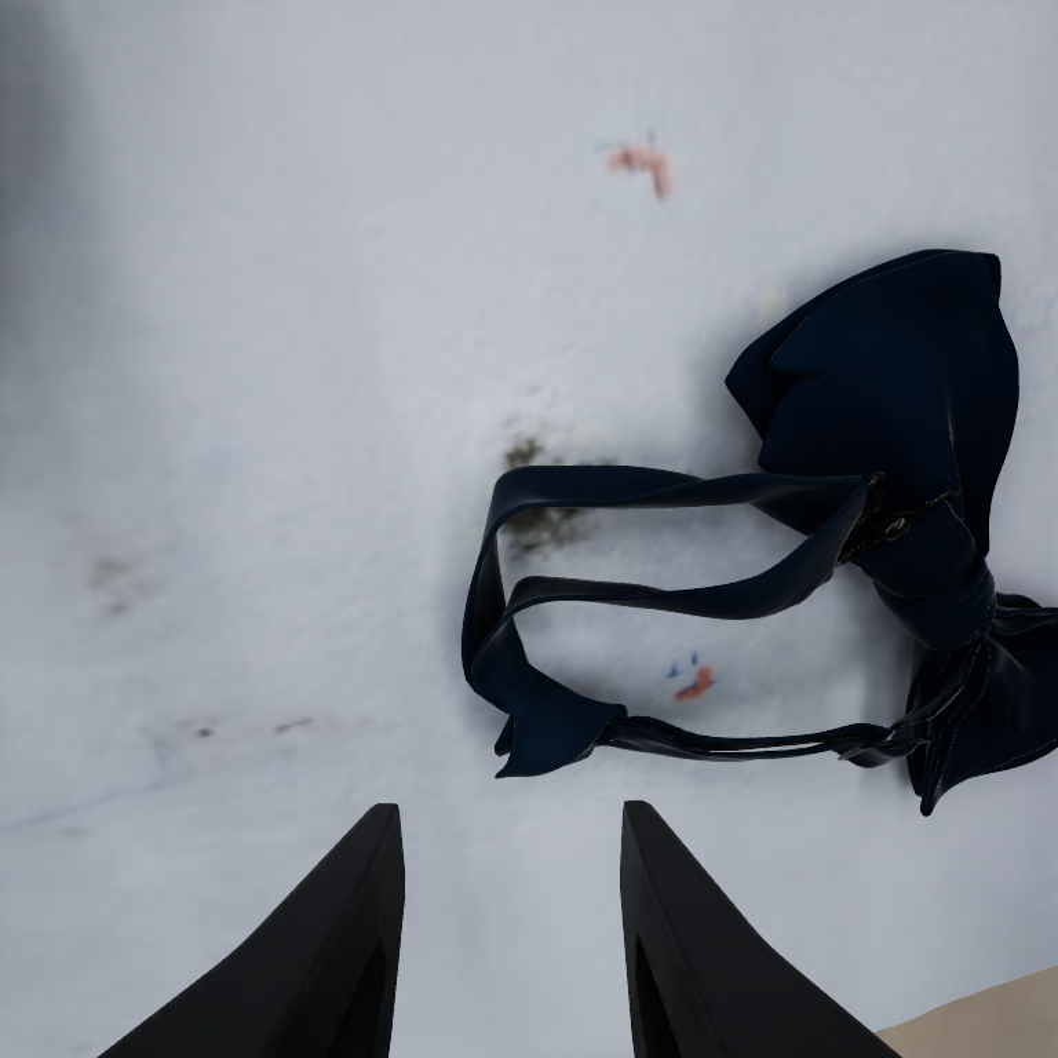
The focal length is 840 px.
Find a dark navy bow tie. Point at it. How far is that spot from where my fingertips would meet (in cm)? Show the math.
Where the fingertips would meet: at (511, 841), depth ≈ 10.5 cm
Dark navy bow tie: at (882, 441), depth ≈ 13.6 cm
Ahead = object depth - fingertip depth = 13.6 - 10.5 = 3.1 cm
Right of the fingertips ≈ 6.0 cm
Down from the fingertips ≈ -5.3 cm
Distance = sqrt(ahead^2 + right^2 + down^2) = sqrt(3.1^2 + 6.0^2 + (-5.3)^2) = 8.6 cm
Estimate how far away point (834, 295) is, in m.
0.130
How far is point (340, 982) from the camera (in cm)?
7.4
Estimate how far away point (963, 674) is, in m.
0.149
